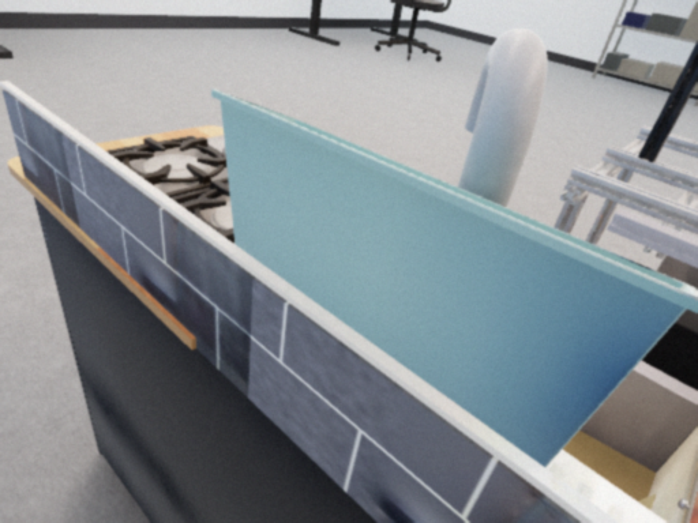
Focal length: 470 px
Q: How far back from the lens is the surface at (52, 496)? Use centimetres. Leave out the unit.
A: 74.1
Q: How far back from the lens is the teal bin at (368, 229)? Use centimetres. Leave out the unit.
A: 20.0
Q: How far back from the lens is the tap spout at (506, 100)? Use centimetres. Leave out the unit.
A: 20.7
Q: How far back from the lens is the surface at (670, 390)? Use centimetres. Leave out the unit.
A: 39.7
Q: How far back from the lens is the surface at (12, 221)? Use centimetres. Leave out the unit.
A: 133.6
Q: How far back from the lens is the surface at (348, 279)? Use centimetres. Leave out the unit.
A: 22.3
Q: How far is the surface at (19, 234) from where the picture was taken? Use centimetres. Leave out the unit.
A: 128.8
